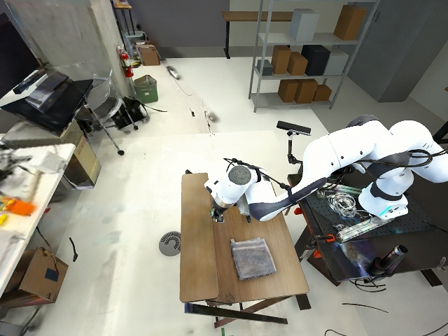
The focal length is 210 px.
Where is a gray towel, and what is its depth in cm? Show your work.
Pixel: (254, 252)
Edges: (249, 240), (258, 277)
Span in pixels = sqrt((258 - 249)**2 + (277 - 240)**2) = 38 px
True span ~ 16.9 cm
Depth = focal length * true span / span in pixels = 210 * 16.9 / 38 = 93.4 cm
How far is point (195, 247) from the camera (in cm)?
92.1
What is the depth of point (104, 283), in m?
1.567
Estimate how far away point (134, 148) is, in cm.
256.9
